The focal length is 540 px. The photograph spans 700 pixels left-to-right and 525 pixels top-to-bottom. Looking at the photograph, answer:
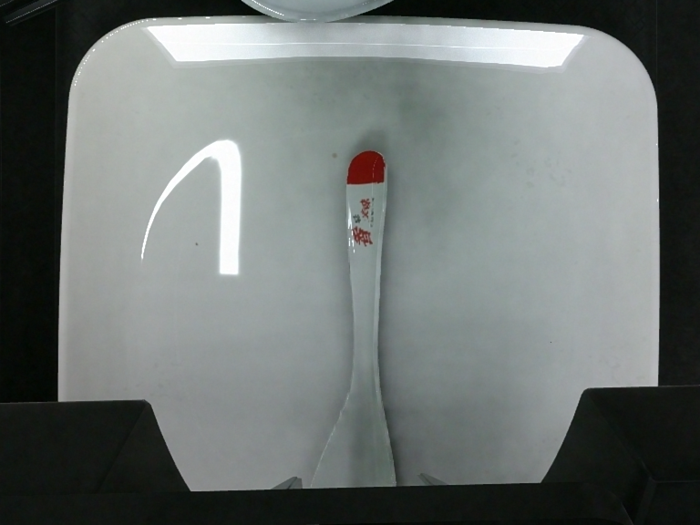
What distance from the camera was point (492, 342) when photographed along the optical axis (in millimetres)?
228

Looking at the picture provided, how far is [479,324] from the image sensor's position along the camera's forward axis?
228mm

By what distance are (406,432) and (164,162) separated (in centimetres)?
15.3

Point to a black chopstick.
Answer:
(38,7)

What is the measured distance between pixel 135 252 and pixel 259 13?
0.117 m

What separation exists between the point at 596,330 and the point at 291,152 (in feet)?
0.489

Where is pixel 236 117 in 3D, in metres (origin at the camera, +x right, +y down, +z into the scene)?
(-0.048, -0.062, 0.228)

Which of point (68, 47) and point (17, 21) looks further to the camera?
point (68, 47)

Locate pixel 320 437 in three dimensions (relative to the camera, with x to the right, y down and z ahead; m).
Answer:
(-0.013, 0.074, 0.227)

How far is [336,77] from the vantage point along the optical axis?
228 millimetres

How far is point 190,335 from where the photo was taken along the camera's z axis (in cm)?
22.8

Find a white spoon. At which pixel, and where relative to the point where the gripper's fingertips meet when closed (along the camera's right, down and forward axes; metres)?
(349, 447), offset (-0.003, 0.013, 0.073)

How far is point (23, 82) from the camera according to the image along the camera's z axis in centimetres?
22.8

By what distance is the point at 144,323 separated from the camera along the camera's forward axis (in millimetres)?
228

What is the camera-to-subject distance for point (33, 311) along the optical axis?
0.754 ft

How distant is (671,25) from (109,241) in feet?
0.844

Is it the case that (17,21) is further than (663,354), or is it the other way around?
(663,354)

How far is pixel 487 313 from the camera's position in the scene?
22.8 cm
